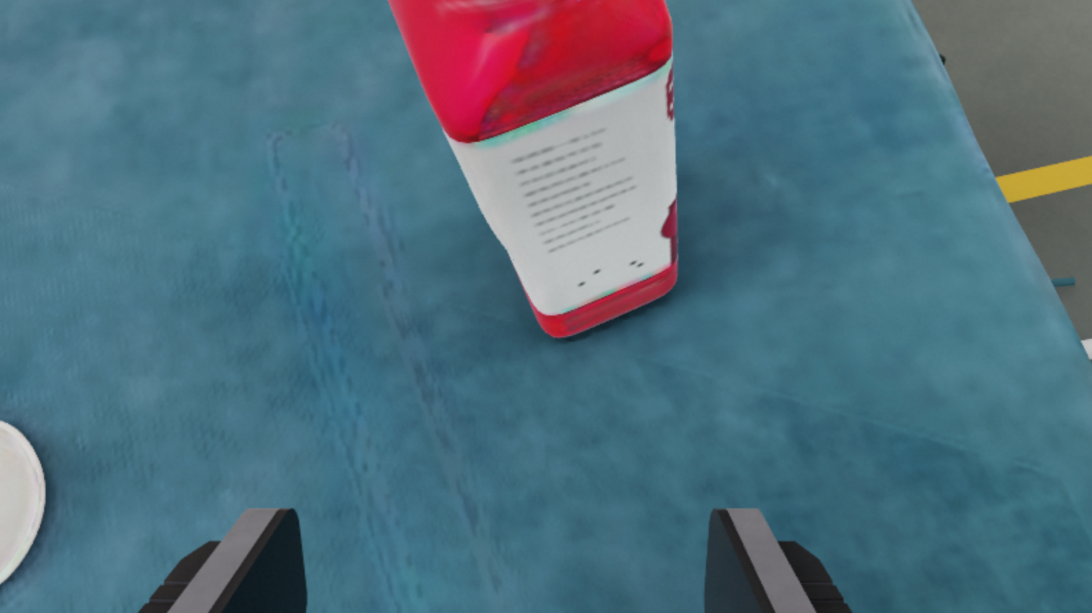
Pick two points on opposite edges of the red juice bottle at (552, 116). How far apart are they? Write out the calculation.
Physical size ≈ 5.6 cm
Endpoints: (456, 155), (672, 69)
Apparent size = √((672 − 456)² + (155 − 69)²) = 232 px
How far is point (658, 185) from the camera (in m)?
0.23
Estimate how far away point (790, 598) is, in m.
0.10
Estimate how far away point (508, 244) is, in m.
0.23
